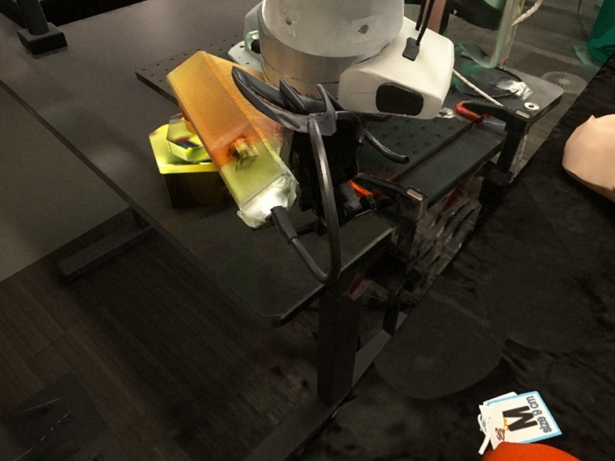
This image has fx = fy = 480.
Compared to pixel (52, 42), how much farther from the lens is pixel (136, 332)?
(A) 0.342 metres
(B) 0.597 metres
(B)
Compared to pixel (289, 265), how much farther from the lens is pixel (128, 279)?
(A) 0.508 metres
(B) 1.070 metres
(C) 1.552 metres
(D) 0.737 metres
(B)
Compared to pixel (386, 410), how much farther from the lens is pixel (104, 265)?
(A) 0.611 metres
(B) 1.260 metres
(B)
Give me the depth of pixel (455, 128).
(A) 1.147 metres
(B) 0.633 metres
(B)
